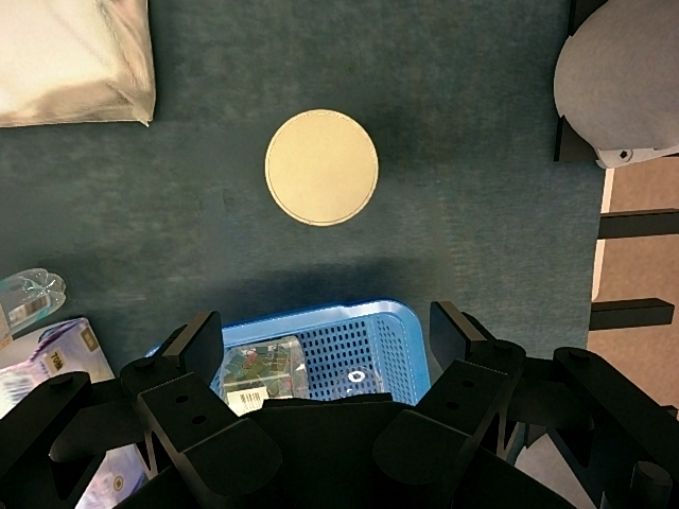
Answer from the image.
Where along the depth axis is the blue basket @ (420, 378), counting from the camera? 343 millimeters.
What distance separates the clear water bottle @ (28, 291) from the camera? 353 millimeters.
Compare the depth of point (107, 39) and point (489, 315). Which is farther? Point (489, 315).
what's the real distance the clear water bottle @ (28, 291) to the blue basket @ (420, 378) 394 millimeters.
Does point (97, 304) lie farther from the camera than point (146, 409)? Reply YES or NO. YES.
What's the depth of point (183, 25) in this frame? 348 millimeters.
